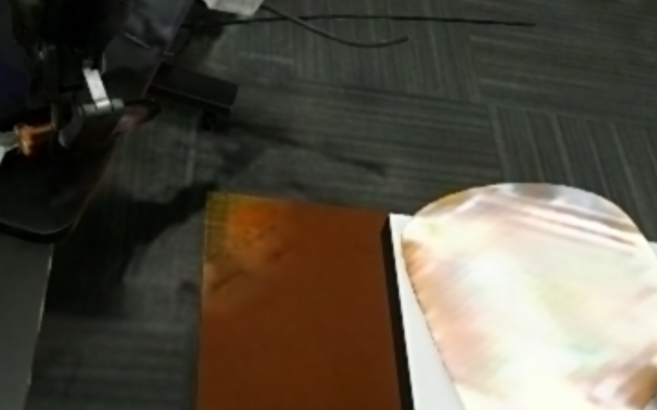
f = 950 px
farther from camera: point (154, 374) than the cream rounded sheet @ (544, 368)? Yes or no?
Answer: yes
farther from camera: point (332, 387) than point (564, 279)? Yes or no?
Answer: yes
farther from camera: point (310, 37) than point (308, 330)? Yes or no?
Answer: yes
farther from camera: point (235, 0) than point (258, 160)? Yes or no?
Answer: no
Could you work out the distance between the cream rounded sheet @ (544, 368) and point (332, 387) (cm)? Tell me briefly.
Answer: That's roughly 73 centimetres.
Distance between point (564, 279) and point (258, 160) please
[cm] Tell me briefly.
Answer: I'd say 99 centimetres.
